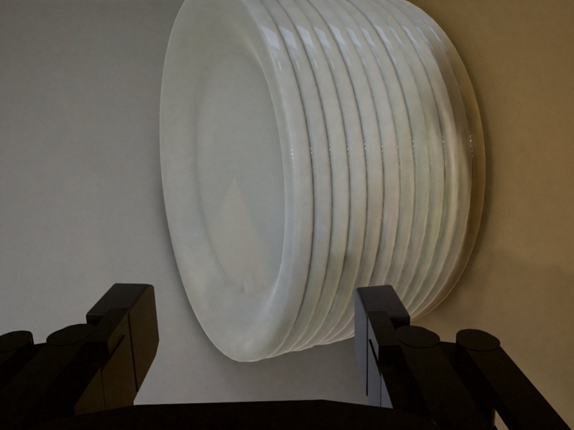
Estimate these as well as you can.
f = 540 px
Q: Estimate the true distance between the white plate at [235, 194] and pixel [136, 150]. (in cm) Number only.
A: 14.7
Q: Estimate how far pixel [441, 224] lies from pixel [204, 388] in the physical scene. (in cm) Number only.
A: 18.4
Q: For this image, is pixel [144, 322] less than 30 centimetres away from the camera?
A: Yes
Q: depth from camera for the white plate at [235, 194]
(in cm) Number only.
A: 30.1
